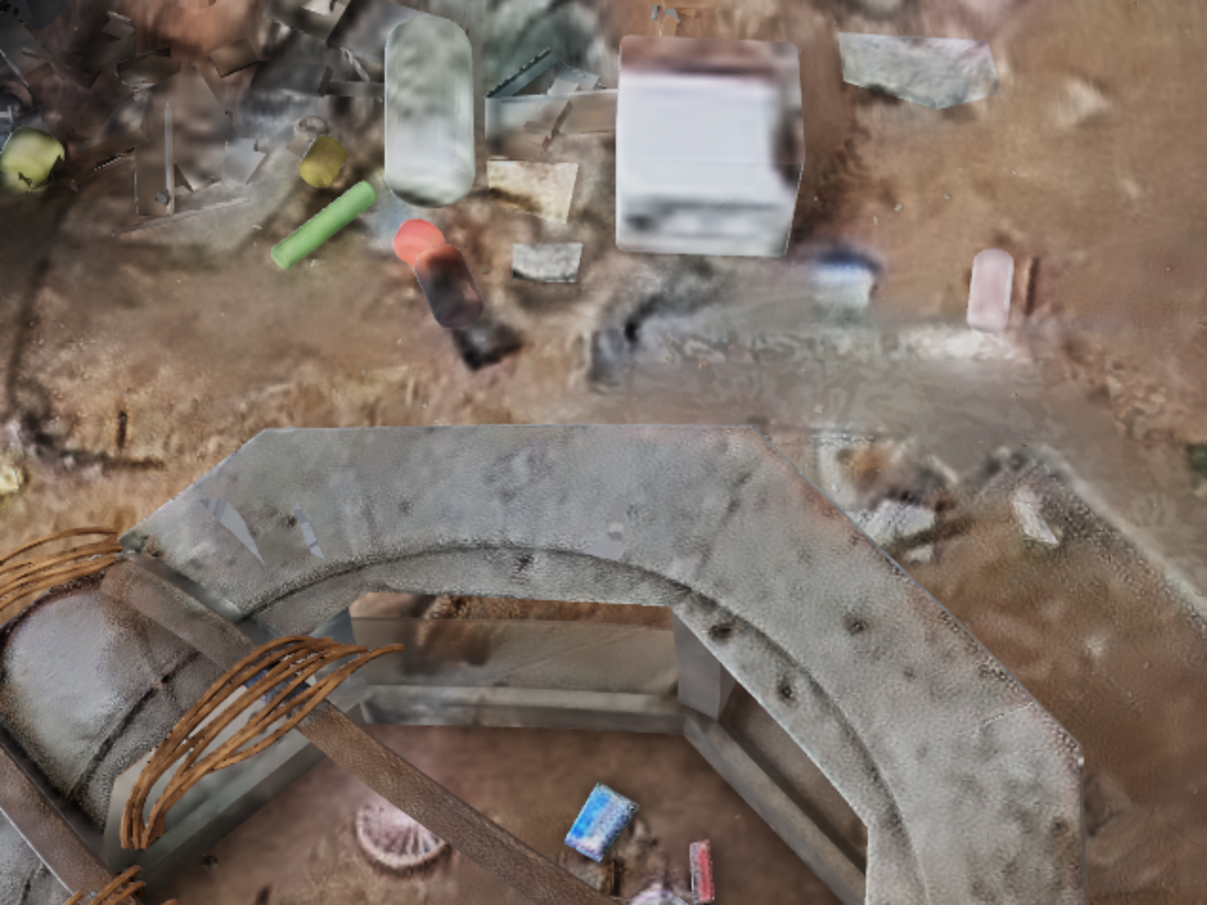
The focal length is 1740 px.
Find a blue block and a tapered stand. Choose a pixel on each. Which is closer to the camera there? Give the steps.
Blue block: at (595, 813), depth: about 93.1 cm
Tapered stand: at (861, 705), depth: about 61.2 cm
Comparison: 61.2 < 93.1
Closer to the camera: tapered stand
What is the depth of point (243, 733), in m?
0.566
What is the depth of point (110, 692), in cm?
58.5
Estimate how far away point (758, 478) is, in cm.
64.8
